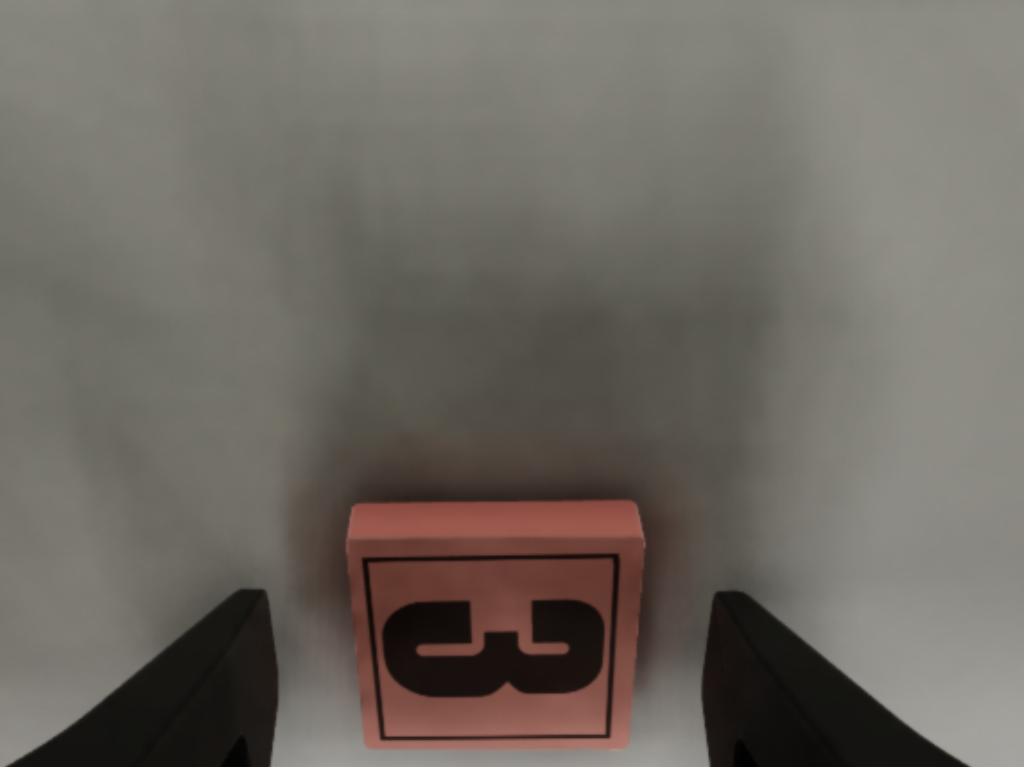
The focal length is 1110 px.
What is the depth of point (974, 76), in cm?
9.3
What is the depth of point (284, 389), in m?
0.110
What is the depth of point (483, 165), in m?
0.098
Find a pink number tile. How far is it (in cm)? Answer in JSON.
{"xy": [515, 579], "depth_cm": 11.3}
